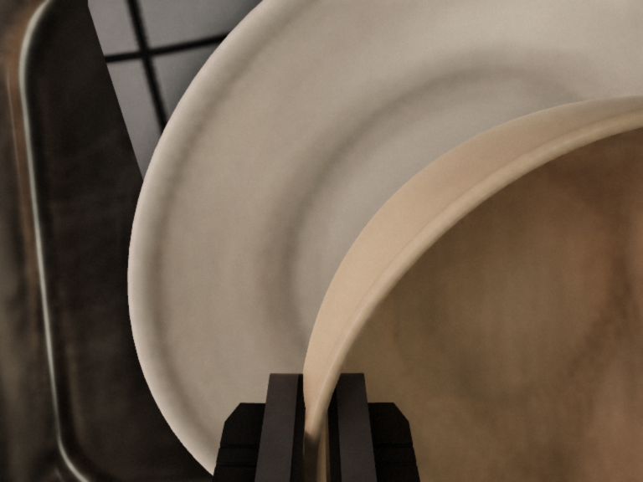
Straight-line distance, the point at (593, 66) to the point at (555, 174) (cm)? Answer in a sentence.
Measured point to point, the point at (593, 66) and the point at (555, 174) are 3.5 centimeters apart.

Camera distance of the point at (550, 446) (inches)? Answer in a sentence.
From the viewpoint of this photo, the point at (550, 446) is 7.2 inches away.

